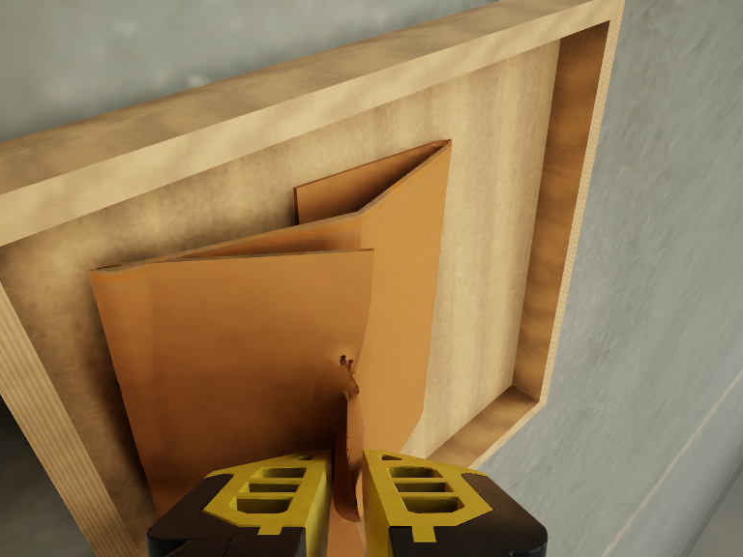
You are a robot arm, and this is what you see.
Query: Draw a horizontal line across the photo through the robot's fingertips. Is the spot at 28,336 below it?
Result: No.
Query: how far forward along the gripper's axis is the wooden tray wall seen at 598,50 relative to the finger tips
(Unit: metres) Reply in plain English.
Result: Moving straight along its axis, the tool tip reaches the level of the wooden tray wall seen at 598,50 after 0.077 m.
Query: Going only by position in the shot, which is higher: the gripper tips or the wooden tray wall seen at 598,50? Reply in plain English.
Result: In the shot, the wooden tray wall seen at 598,50 appears higher than the gripper tips.
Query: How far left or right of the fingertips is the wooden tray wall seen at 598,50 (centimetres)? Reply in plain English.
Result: The lateral shift required before the jaws line up with the wooden tray wall seen at 598,50 is 8.7 cm to the right.
